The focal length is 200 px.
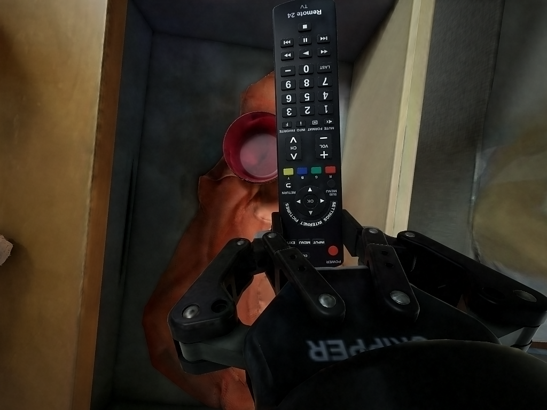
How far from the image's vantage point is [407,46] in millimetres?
237

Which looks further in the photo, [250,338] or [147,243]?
[147,243]

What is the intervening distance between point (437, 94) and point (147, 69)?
2.887 ft

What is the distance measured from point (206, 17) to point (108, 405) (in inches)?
28.74

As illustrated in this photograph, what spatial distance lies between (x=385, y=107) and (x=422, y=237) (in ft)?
0.752

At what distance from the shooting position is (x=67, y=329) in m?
0.168

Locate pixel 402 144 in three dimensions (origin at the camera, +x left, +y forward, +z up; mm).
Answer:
(-147, 226, 68)

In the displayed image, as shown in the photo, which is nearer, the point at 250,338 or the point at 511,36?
the point at 250,338

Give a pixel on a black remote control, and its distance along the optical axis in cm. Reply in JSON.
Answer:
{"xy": [298, 50], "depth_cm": 15.4}

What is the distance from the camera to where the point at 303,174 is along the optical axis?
6.09 inches

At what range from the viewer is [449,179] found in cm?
60.7

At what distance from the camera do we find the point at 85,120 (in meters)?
0.166

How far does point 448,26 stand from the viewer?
2.227 ft

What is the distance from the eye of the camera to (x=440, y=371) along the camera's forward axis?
1.23 inches

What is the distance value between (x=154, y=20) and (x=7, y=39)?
0.276 metres

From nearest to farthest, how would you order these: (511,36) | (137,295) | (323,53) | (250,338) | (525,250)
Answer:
(250,338), (323,53), (137,295), (525,250), (511,36)

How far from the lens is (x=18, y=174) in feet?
0.539

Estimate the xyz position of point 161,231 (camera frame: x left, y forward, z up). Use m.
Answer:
(0.221, 0.391, -0.053)
